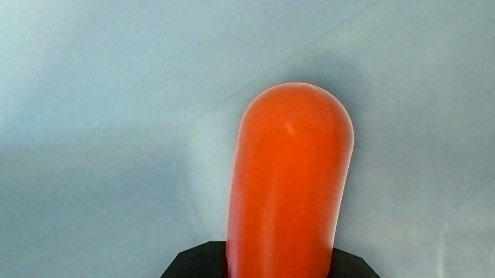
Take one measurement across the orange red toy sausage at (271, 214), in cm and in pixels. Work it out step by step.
Physical size ≈ 2.4 cm
Edges: (228, 207), (336, 225)
Size in pixels = √((336 − 228)² + (225 − 207)²) = 109 px
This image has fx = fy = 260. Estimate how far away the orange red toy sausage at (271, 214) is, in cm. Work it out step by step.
Distance = focal length × physical size / size in pixels = 260 × 2.4 / 109 = 5.7 cm
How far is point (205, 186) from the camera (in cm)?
9.6
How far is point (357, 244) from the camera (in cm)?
7.3
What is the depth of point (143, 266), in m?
0.081
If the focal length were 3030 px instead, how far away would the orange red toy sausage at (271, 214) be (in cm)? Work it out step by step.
Distance = focal length × physical size / size in pixels = 3030 × 2.4 / 109 = 66.7 cm
